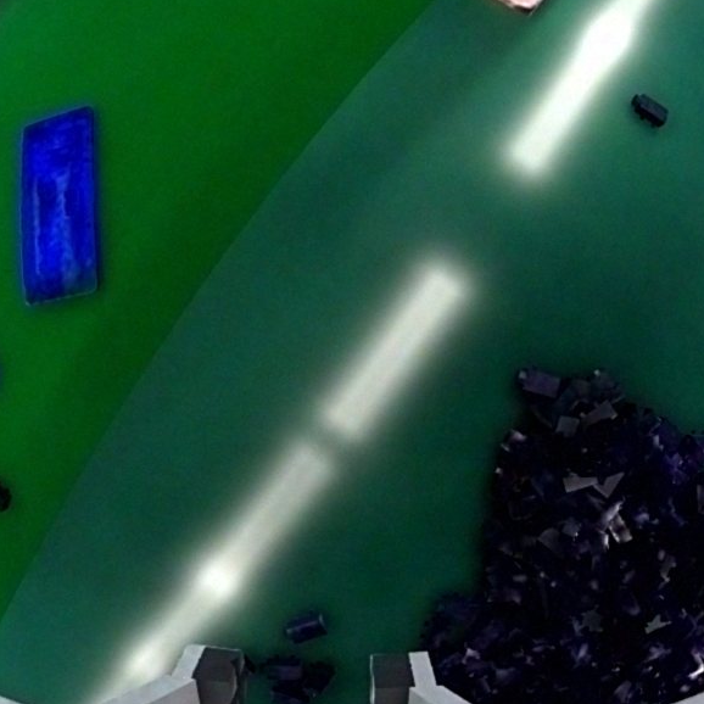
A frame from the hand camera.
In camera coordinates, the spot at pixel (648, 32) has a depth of 13.8 cm.
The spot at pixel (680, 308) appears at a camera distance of 14.1 cm.
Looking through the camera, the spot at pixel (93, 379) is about 14.4 cm away.
